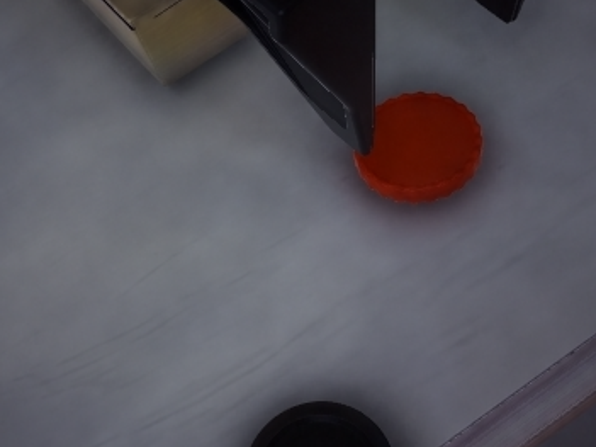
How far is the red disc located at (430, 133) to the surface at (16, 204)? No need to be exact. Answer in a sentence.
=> It's about 12 centimeters.
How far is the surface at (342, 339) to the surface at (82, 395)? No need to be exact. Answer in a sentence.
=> It's about 6 centimeters.
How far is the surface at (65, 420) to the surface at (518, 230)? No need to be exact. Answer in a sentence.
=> It's about 12 centimeters.
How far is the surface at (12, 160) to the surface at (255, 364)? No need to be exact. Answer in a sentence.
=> It's about 10 centimeters.
